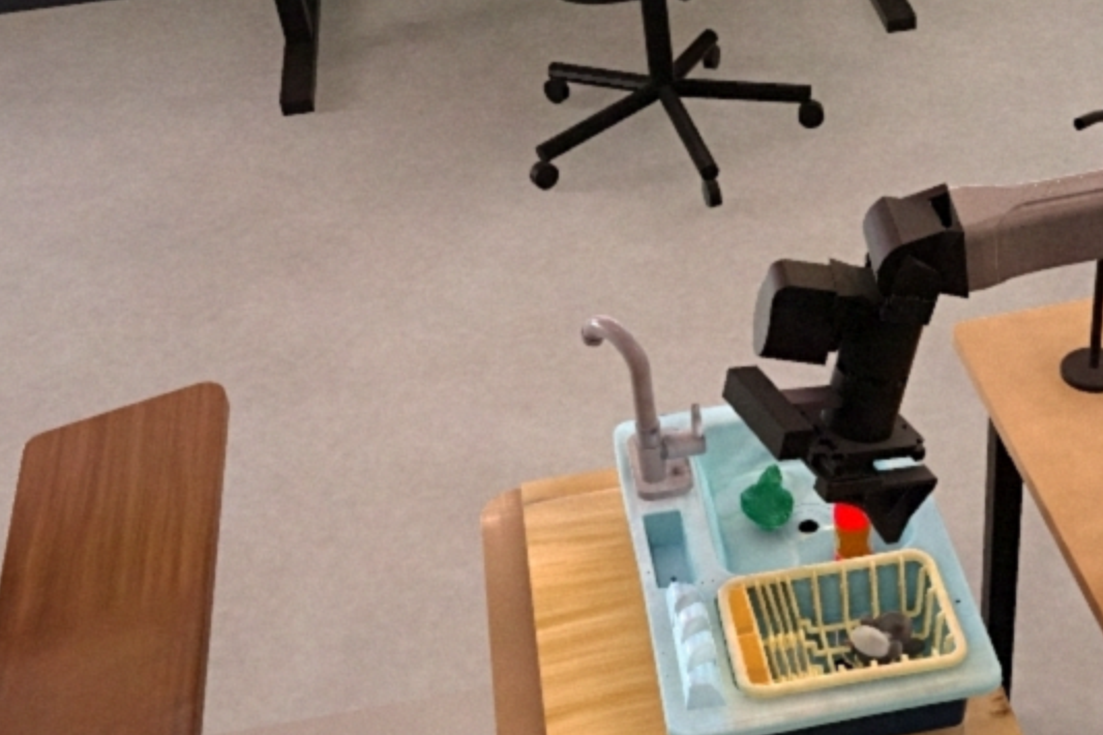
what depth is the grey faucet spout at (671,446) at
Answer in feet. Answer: About 5 feet.
